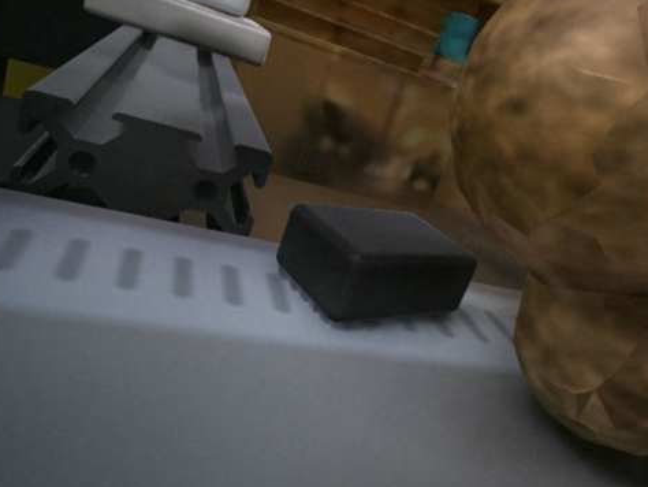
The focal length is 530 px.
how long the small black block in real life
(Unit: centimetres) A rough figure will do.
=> 5 centimeters.
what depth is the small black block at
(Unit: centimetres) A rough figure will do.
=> 12 centimeters.
